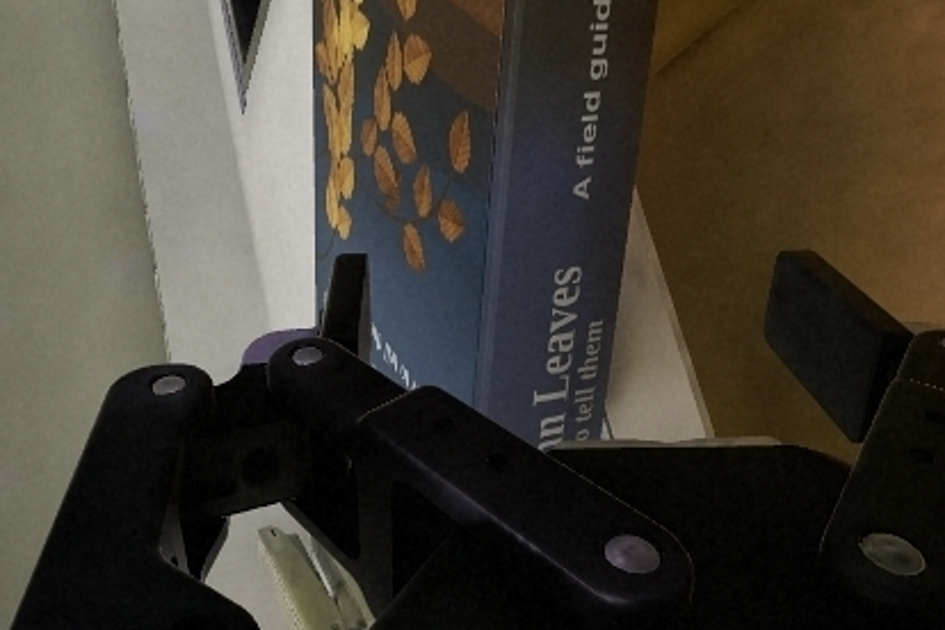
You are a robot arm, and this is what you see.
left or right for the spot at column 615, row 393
It's right for the spot at column 615, row 393.
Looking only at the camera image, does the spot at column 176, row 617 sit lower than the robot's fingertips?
Yep.
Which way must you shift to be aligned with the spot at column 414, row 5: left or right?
Looks like left.
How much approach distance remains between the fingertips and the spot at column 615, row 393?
Approx. 6.1 cm.
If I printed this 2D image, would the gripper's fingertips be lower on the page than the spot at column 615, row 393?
Nope.
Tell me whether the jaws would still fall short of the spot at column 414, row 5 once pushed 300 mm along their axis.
nope
